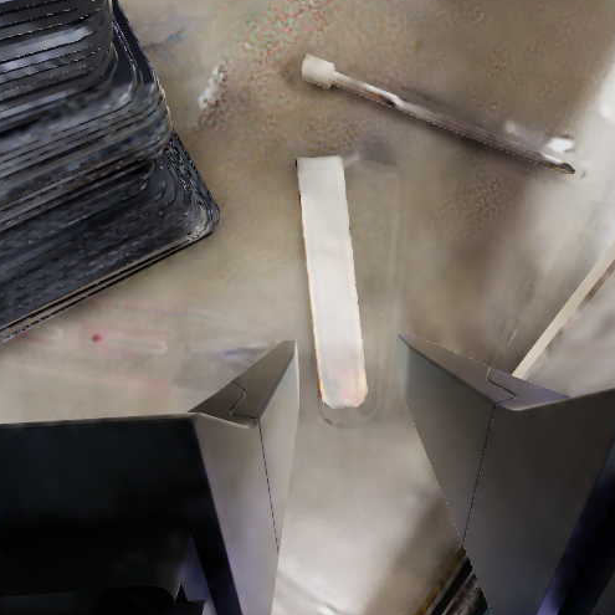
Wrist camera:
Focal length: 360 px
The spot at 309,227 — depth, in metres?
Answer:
0.139 m.
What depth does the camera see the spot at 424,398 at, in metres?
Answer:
Depth: 0.085 m.
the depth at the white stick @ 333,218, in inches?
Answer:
5.5 in.
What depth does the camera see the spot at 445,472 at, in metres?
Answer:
Estimated at 0.076 m.
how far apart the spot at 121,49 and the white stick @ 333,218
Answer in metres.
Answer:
Just about 0.077 m.
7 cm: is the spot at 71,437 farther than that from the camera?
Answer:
no
